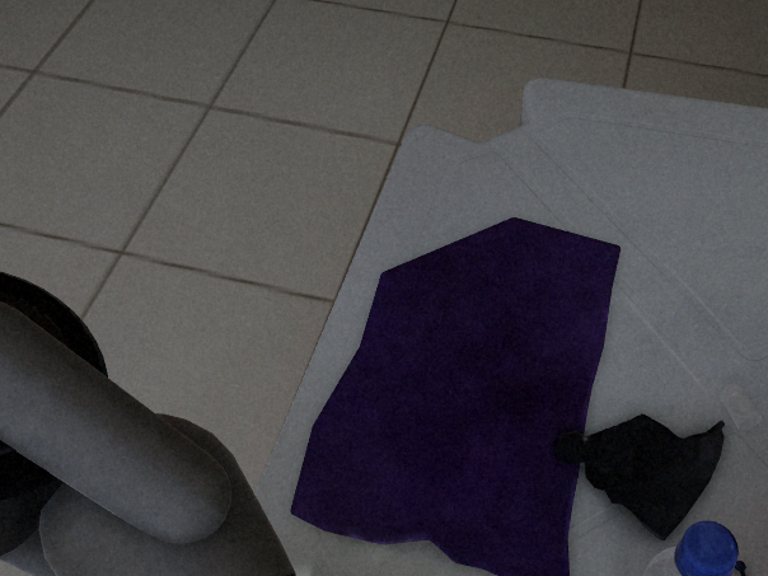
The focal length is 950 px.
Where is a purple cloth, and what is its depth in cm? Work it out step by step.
Pixel: (399, 424)
Opposite edges: (353, 357), (585, 419)
Size in pixels = √((585 - 353)² + (419 - 357)²) = 240 px
Physical size ≈ 21.4 cm
Distance from the camera = focal length · physical size / size in pixels = 950 · 21.4 / 240 = 84.7 cm
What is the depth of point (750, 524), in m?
0.76
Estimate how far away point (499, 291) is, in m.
0.91
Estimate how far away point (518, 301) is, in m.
0.90
